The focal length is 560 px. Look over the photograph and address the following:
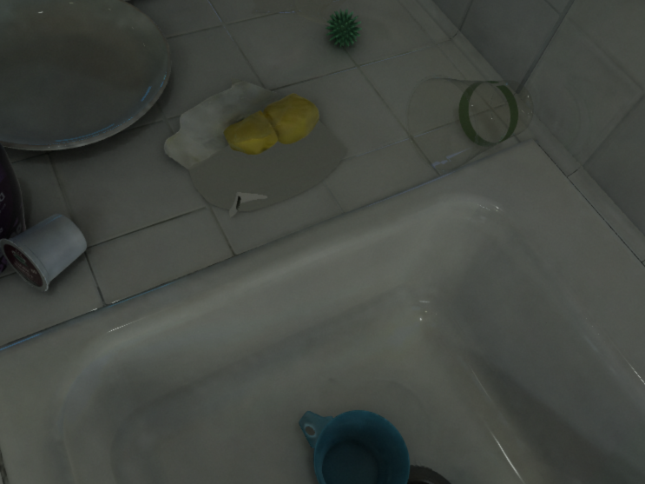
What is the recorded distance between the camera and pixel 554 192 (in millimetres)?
571

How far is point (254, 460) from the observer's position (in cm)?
58.9

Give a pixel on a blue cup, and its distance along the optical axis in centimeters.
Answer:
(349, 468), 59.9 centimeters

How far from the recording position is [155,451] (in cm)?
57.5

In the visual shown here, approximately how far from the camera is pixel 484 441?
63.7 cm

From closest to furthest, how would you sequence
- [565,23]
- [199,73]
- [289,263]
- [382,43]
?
[289,263], [565,23], [199,73], [382,43]

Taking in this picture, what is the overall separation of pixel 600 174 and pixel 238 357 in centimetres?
41.5

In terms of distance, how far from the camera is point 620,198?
1.820ft

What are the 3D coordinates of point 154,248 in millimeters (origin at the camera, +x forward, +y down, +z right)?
(477, 5, -144)

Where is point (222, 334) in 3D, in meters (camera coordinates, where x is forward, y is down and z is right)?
(0.524, 0.086, -0.094)

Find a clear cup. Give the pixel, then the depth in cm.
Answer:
[443, 139], 58.2 cm

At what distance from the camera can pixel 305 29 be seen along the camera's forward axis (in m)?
0.648

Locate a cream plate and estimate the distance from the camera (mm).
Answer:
(47, 82), 545 mm

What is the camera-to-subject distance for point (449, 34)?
2.226 feet

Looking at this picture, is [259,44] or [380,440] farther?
[259,44]

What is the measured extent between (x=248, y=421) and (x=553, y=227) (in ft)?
1.226

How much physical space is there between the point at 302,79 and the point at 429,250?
0.233 meters

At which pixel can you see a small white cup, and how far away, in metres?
(31, 248), 0.412 metres

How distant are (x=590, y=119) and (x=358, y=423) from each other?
38.3cm

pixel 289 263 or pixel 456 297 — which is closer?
pixel 289 263

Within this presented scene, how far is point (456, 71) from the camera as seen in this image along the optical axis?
64.7 cm
